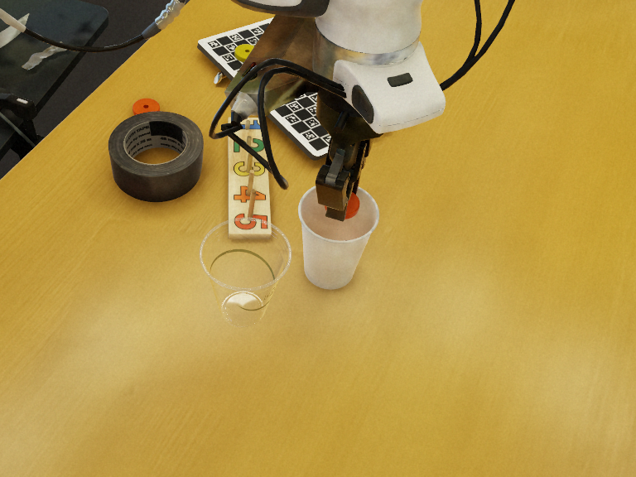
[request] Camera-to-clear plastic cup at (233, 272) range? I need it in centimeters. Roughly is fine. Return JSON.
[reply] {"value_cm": 82}
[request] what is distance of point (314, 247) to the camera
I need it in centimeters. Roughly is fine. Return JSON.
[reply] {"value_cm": 80}
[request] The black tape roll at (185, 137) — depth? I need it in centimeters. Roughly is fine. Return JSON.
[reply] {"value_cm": 93}
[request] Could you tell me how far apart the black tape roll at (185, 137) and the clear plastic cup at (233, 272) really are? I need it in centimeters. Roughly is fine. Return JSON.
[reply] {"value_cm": 22}
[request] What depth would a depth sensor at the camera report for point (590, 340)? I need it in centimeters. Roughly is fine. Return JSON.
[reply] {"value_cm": 85}
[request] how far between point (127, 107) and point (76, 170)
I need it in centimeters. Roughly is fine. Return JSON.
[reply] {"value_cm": 14}
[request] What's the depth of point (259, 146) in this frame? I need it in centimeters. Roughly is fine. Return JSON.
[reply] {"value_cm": 98}
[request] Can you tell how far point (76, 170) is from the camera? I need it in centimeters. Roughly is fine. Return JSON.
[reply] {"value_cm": 94}
